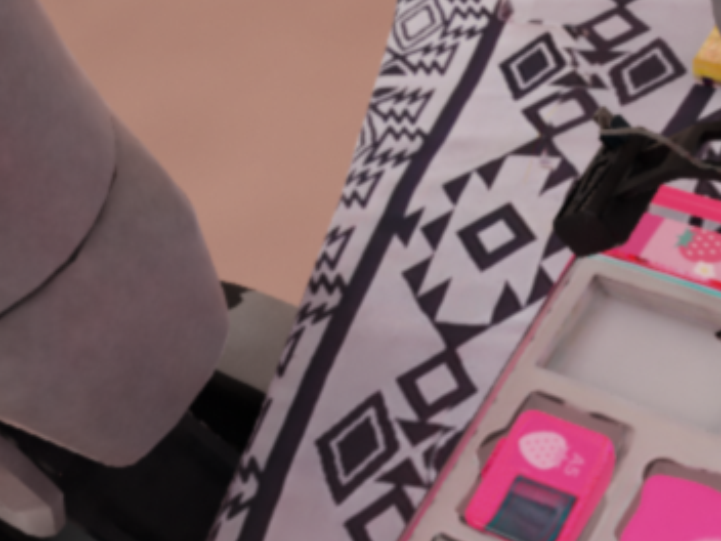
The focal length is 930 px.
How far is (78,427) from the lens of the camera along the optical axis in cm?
60.2

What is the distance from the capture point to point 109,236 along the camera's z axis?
1.867ft

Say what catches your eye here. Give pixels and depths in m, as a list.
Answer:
- pink sharpener (527, 474): 0.531 m

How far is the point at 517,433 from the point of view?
550 mm

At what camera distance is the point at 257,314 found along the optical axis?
1.257 meters

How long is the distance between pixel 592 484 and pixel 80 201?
1.059 ft

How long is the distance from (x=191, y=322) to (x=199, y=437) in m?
0.470

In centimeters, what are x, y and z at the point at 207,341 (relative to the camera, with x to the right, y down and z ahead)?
(-10.5, 5.1, 68.3)

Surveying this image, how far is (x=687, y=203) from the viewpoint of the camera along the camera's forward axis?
2.240 feet

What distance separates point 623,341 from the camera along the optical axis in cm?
59.4

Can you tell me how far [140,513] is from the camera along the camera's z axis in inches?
42.21

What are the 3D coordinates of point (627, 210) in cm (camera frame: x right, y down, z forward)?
(13.1, -3.1, 45.3)

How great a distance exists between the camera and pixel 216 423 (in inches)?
50.79
